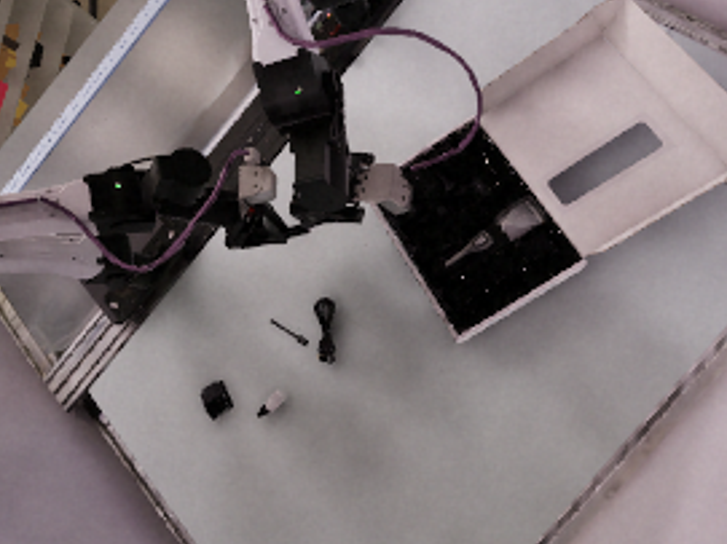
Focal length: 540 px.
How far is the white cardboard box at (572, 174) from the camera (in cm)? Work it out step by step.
Physical span ≈ 28.5 cm
Edges: (507, 70), (616, 243)
Span in the image = √((616 - 507)² + (243 - 70)²) = 204 px
Distance = focal length × physical span / span in the image = 540 × 28.5 / 204 = 75.4 cm
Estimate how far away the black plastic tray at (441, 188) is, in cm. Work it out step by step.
Physical span ≈ 20.0 cm
Edges: (415, 265), (530, 188)
Span in the image = √((530 - 415)² + (265 - 188)²) = 138 px
Distance = focal length × physical span / span in the image = 540 × 20.0 / 138 = 78.3 cm
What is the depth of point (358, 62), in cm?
98.2
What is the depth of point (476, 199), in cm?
83.4
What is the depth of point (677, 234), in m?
0.752
